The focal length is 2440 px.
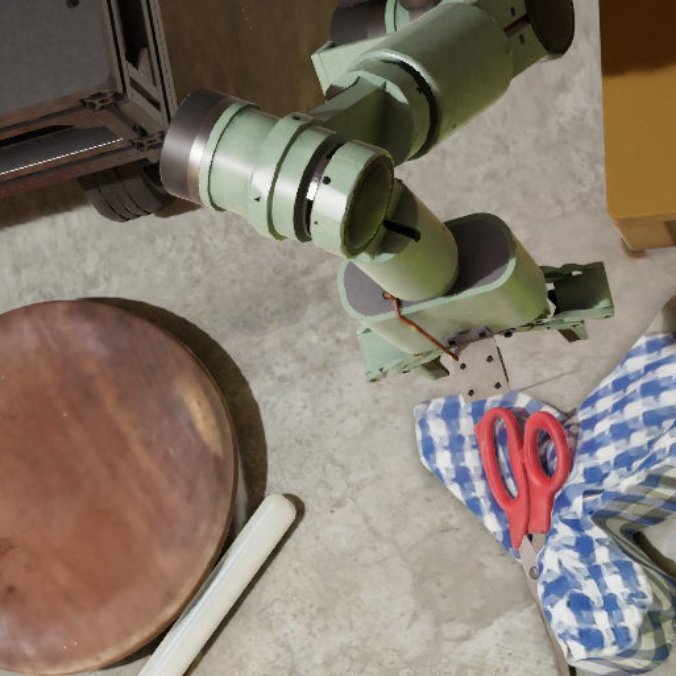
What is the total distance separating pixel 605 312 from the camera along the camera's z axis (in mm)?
1419

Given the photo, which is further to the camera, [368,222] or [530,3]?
[530,3]

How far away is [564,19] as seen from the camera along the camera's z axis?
1449 millimetres

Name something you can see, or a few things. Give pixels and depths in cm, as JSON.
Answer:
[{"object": "white rolling pin", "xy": [261, 530], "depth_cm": 180.1}, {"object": "round wooden board", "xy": [62, 469], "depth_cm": 183.1}]

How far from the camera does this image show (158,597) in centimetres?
178.7

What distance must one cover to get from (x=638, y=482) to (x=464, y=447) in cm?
15.5

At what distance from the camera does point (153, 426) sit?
1.82 m

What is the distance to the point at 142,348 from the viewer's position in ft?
6.02

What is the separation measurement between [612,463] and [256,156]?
0.61 metres

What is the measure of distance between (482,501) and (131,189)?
0.34 m

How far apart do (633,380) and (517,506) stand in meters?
0.12

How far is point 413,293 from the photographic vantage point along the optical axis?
128.0 cm

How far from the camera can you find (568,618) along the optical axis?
1693 millimetres

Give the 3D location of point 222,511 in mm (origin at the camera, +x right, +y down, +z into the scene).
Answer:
(-85, 127, 1789)

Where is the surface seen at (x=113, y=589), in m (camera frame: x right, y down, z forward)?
(-0.165, 0.185, 1.799)

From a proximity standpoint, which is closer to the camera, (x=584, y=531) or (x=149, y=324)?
(x=584, y=531)

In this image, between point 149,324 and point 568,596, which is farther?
point 149,324

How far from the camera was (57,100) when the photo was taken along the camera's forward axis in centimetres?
154.8
